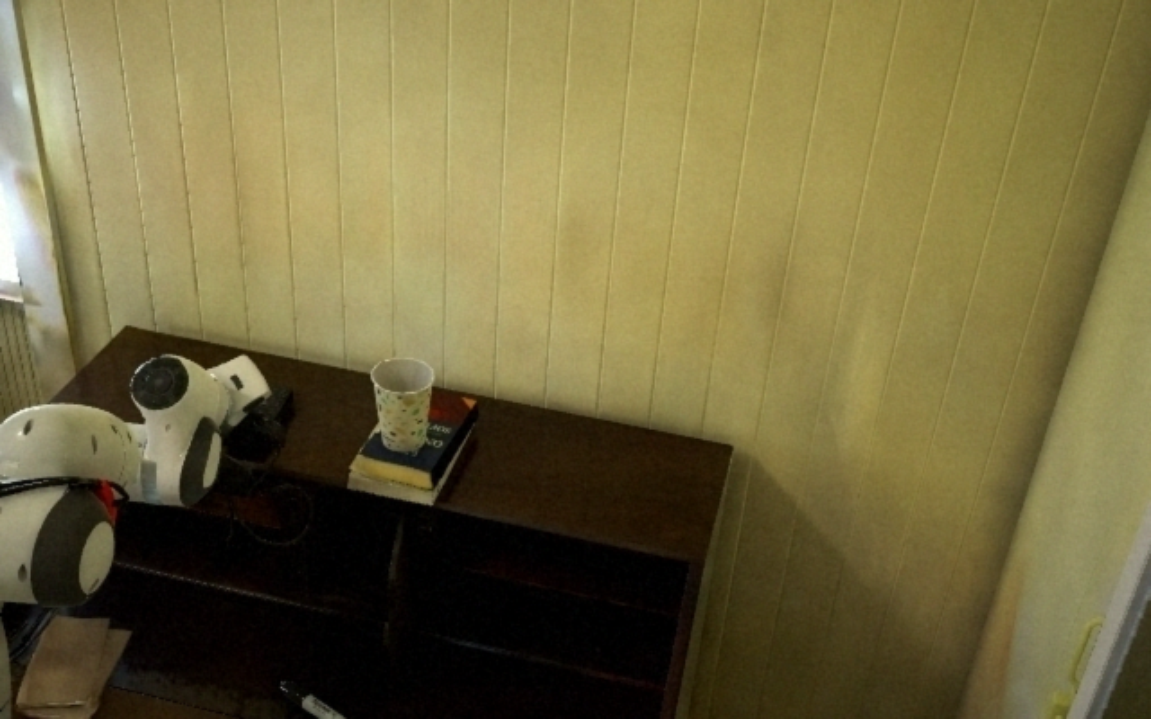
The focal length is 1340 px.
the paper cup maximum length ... 13 cm
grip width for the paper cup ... 7 cm
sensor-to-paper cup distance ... 184 cm
